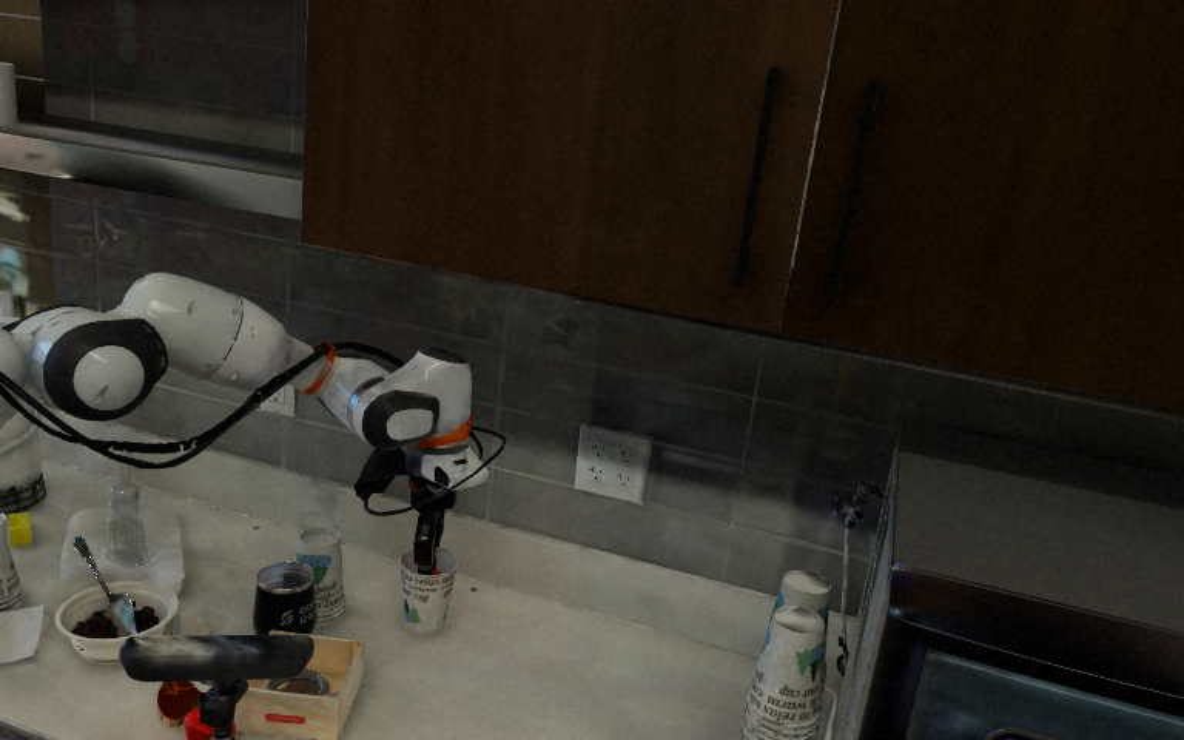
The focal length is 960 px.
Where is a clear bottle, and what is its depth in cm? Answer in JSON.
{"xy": [125, 531], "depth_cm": 153.1}
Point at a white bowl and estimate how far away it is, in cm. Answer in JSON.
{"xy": [105, 646], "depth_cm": 129.1}
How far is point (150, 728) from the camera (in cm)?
121.1
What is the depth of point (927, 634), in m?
0.802
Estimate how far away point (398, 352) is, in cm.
159.9
